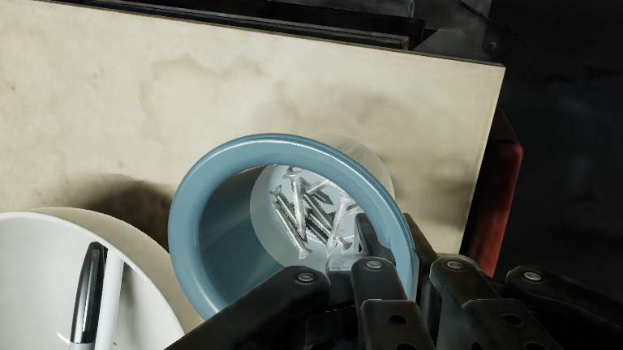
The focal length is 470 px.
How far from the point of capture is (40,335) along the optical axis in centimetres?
27.3

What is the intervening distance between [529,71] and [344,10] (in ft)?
2.695

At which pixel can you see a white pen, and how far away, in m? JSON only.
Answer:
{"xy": [105, 330], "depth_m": 0.240}

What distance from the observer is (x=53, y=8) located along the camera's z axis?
227 mm

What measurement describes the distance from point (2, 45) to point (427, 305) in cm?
24.3

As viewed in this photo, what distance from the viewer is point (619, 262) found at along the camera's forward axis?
3.644 ft

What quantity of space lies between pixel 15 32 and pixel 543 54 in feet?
3.351

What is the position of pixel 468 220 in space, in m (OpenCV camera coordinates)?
(0.077, 0.022, 0.231)

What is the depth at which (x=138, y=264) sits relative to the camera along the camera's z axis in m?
0.196

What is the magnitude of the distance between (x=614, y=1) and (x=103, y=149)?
3.457 ft

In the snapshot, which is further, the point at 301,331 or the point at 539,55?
the point at 539,55

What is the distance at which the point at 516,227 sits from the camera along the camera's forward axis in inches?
45.14

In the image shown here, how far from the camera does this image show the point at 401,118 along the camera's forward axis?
19.8 centimetres

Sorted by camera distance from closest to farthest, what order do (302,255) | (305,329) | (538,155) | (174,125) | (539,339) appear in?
(539,339) → (305,329) → (302,255) → (174,125) → (538,155)

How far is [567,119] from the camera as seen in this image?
1038 mm

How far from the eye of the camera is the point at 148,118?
231 mm

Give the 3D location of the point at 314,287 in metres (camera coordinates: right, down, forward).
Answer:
(0.001, 0.027, 0.112)
